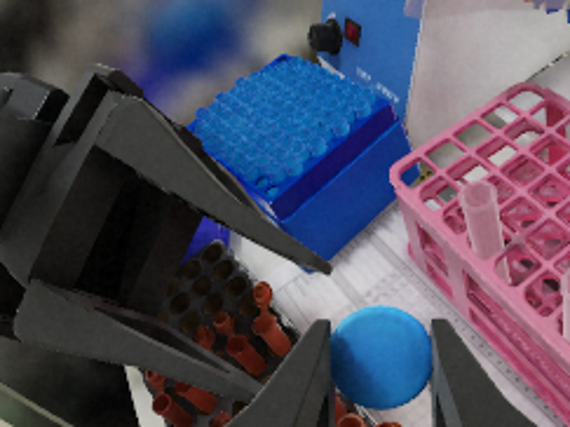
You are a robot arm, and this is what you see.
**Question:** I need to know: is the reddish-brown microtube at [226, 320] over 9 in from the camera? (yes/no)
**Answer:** yes

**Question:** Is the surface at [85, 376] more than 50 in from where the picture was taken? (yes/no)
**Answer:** no

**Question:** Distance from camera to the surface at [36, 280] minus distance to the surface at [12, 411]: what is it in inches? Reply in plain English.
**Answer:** Looks like -18.2 in.

